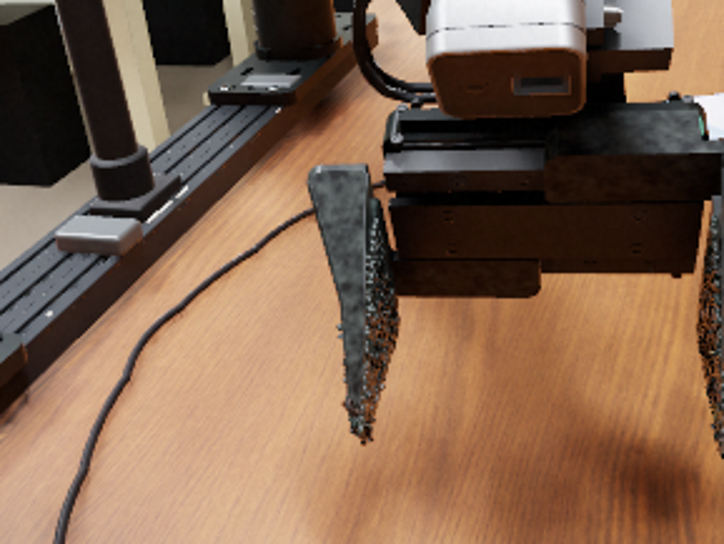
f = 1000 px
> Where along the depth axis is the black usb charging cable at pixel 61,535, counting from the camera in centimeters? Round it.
The camera is 37 cm from the black usb charging cable at pixel 61,535.
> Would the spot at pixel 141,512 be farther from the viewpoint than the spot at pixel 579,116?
yep
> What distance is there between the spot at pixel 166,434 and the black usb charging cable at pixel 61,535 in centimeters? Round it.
It comes to 7 cm.
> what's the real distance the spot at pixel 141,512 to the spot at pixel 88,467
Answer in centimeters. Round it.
Somewhere around 4 cm.
